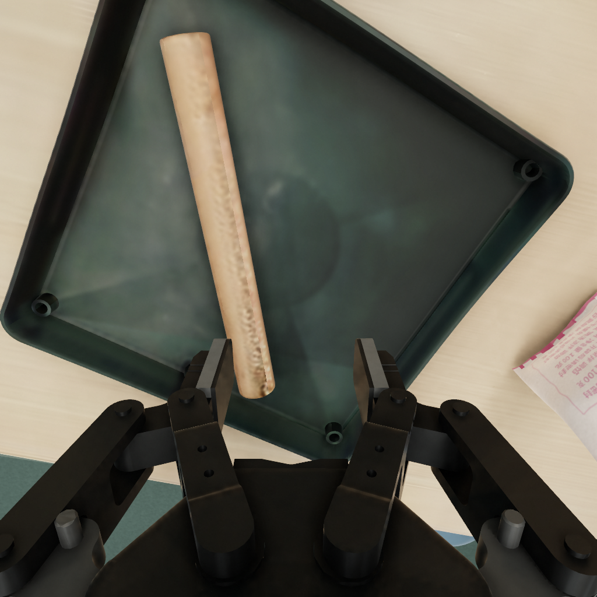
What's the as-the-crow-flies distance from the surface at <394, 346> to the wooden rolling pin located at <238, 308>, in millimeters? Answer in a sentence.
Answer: The distance from the surface at <394, 346> to the wooden rolling pin located at <238, 308> is 127 mm.
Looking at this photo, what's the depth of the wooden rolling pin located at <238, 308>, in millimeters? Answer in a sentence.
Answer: The depth of the wooden rolling pin located at <238, 308> is 311 mm.
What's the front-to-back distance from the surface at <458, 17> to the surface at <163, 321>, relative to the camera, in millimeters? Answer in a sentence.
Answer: Along the optical axis, the surface at <163, 321> lies beyond the surface at <458, 17> by 78 mm.
